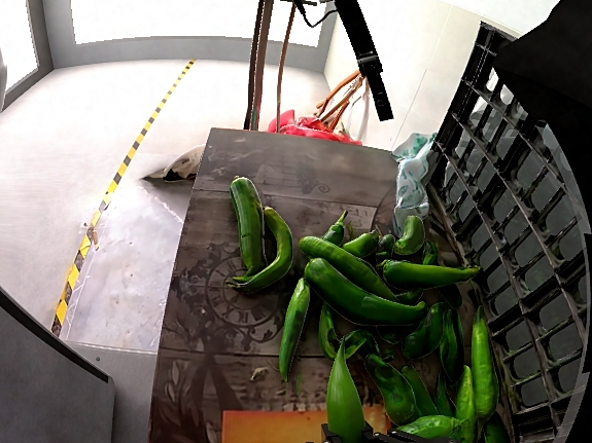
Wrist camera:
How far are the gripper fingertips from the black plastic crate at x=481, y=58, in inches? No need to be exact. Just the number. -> 16
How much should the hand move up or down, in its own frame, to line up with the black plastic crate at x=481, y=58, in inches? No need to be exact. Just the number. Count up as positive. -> 14
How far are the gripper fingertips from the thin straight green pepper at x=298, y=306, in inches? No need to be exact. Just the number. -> 5
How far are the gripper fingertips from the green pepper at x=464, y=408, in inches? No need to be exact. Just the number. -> 5
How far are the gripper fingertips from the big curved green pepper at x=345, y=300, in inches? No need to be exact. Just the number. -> 5
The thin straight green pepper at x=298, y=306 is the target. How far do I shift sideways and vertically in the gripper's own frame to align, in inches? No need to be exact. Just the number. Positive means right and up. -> -1, 3
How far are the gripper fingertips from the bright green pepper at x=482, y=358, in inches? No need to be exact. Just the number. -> 7
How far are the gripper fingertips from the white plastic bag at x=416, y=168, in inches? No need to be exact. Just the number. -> 15
